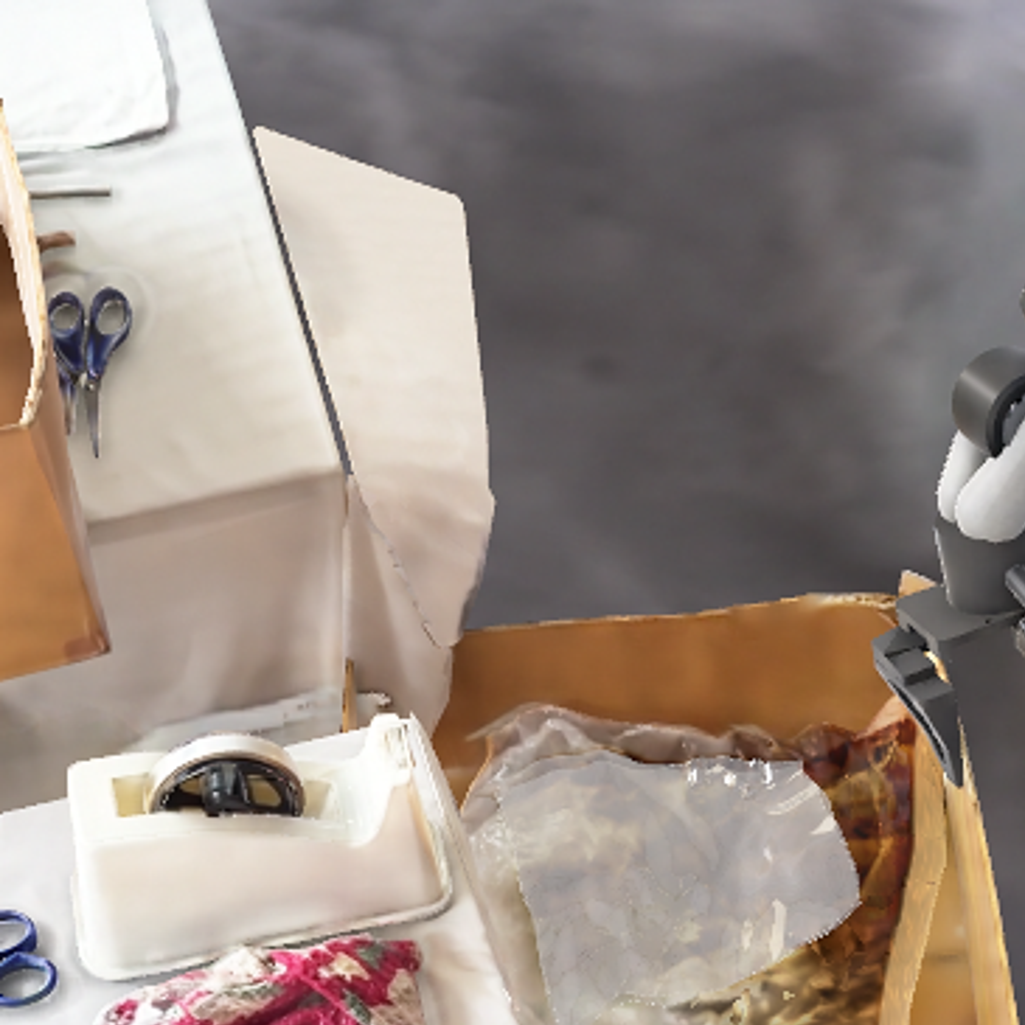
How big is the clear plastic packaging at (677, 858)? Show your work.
Actual size: about 21.3 cm
Edge pixels: (528, 908), (830, 809)
Apparent size = sqrt((830 - 528)^2 + (908 - 809)^2) = 318 px
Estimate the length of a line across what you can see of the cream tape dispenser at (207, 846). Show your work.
Actual size: about 20.4 cm
Edge pixels: (73, 875), (423, 802)
Apparent size = sqrt((423 - 73)^2 + (875 - 802)^2) = 358 px
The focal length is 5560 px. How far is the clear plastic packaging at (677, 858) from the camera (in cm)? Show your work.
Distance from the camera = focal length * actual size / apparent size = 5560 * 21.3 / 318 = 372.4 cm
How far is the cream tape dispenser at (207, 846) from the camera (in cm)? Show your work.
Distance from the camera = focal length * actual size / apparent size = 5560 * 20.4 / 358 = 316.8 cm
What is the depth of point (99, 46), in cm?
379.1
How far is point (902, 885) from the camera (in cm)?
359.5
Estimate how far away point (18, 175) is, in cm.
335.9
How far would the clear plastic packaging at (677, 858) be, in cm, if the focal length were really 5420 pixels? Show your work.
Distance from the camera = focal length * actual size / apparent size = 5420 * 21.3 / 318 = 363.0 cm
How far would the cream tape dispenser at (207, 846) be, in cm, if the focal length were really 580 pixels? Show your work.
Distance from the camera = focal length * actual size / apparent size = 580 * 20.4 / 358 = 33.1 cm
